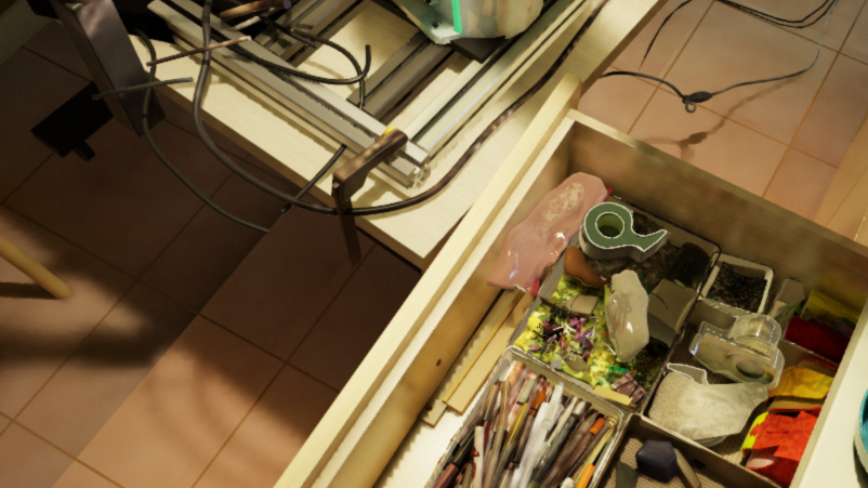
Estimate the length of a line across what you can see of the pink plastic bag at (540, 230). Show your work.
Physical size ~ 5.3 cm
Edges: (526, 219), (564, 248)
Size in pixels = sqrt((564 - 526)**2 + (248 - 219)**2) = 48 px
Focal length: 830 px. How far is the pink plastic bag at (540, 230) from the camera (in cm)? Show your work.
Depth = focal length * physical size / size in pixels = 830 * 5.3 / 48 = 91.6 cm
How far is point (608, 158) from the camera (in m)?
0.915
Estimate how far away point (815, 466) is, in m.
0.664
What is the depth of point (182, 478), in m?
1.565
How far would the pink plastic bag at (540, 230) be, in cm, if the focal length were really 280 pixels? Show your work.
Depth = focal length * physical size / size in pixels = 280 * 5.3 / 48 = 30.9 cm
